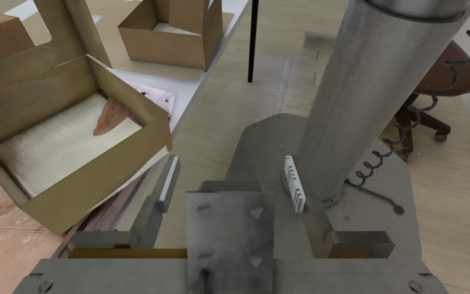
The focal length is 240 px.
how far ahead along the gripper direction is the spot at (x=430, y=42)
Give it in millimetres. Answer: 206 millimetres.
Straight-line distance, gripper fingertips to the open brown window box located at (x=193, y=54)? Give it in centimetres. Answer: 34.3 centimetres.
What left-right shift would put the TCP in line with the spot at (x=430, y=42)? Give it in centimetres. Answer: 26.4 centimetres right.
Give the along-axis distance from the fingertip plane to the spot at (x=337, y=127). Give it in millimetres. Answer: 286 millimetres.
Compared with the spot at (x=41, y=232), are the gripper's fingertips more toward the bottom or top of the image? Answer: Top.
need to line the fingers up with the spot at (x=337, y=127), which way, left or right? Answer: Right.
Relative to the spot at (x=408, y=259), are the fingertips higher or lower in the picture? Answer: Higher.
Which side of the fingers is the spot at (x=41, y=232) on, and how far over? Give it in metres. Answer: 0.204 metres left.
